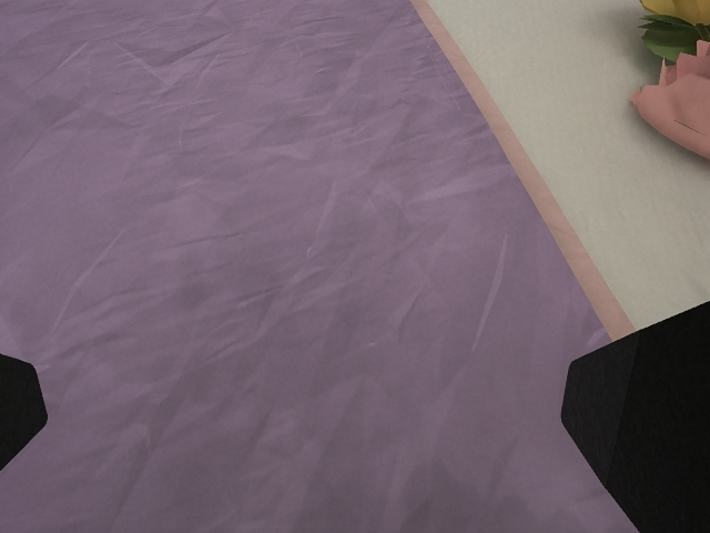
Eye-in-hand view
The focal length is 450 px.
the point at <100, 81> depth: 9 inches
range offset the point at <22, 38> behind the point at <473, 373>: 4 inches
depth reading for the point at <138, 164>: 8 inches
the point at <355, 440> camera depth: 5 inches
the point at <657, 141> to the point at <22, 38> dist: 13 inches
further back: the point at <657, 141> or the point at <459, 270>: The point at <657, 141>
